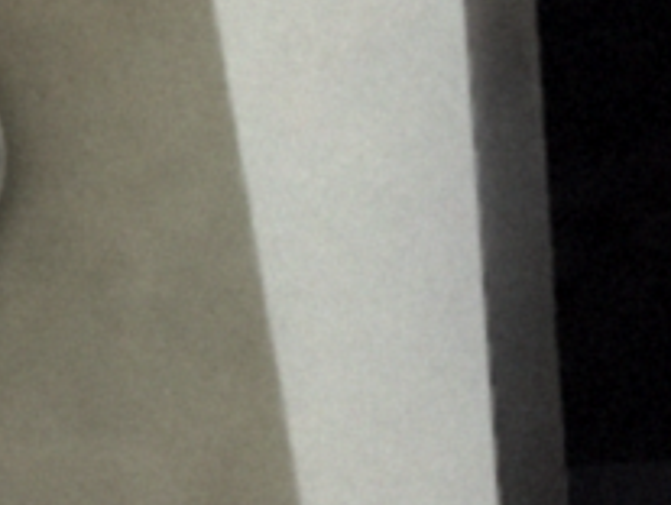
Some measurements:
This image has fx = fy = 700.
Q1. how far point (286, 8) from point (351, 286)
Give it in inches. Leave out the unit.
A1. 2.9

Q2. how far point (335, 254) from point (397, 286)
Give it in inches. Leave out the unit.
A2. 0.7

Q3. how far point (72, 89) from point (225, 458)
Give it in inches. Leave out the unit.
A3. 4.1

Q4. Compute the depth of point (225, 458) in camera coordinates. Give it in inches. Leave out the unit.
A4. 7.1

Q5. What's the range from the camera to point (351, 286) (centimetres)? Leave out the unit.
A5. 18.6

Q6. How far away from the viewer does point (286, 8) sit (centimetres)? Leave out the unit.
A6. 17.8

